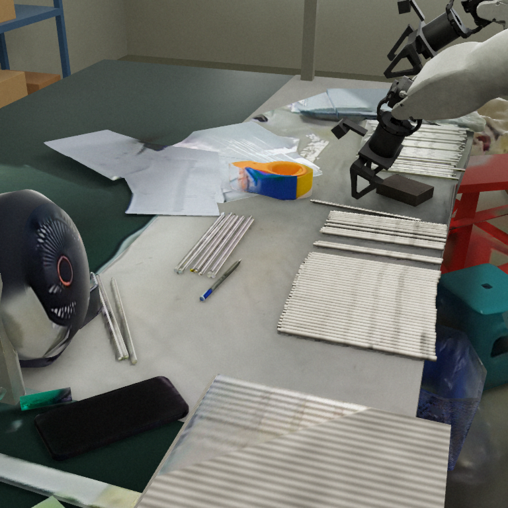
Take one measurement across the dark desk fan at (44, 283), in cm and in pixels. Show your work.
Actual size ≈ 22.9 cm
Edge pixels: (44, 196), (44, 367)
Size in pixels = 367 − 196 = 171 px
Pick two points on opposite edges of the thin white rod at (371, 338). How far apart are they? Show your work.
Actual size ≈ 22.6 cm
Edge pixels: (278, 322), (435, 350)
Size in pixels = √((435 − 278)² + (350 − 322)²) = 159 px
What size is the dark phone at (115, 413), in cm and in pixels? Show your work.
Actual size ≈ 17.1 cm
Edge pixels: (42, 440), (178, 391)
Size in pixels = √((178 − 42)² + (440 − 391)²) = 145 px
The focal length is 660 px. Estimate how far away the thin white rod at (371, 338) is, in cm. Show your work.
Distance from the camera = focal length × actual size ÷ size in pixels = 660 × 22.6 ÷ 159 = 93.8 cm
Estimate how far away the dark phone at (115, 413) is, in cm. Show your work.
Distance from the camera = focal length × actual size ÷ size in pixels = 660 × 17.1 ÷ 145 = 77.8 cm
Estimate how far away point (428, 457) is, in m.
0.572
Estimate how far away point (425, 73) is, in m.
1.114
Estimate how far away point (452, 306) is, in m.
1.889
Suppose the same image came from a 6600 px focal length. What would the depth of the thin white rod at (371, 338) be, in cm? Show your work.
Distance from the camera = focal length × actual size ÷ size in pixels = 6600 × 22.6 ÷ 159 = 938.1 cm
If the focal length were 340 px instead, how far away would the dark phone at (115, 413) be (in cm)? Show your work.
Distance from the camera = focal length × actual size ÷ size in pixels = 340 × 17.1 ÷ 145 = 40.1 cm
